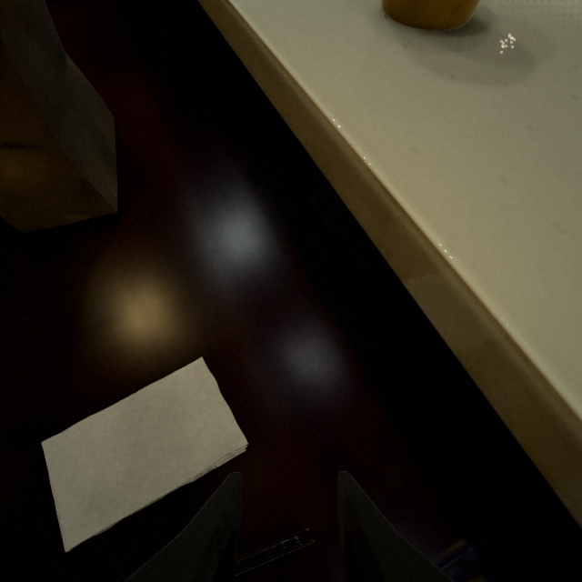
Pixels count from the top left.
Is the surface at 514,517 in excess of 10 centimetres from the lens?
yes
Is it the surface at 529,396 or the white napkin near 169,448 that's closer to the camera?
the surface at 529,396
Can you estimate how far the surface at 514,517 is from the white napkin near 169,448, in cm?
~28.0 centimetres
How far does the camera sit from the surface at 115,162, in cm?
~47.4 centimetres
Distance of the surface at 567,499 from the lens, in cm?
~10.7 centimetres
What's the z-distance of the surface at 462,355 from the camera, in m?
~0.130 metres
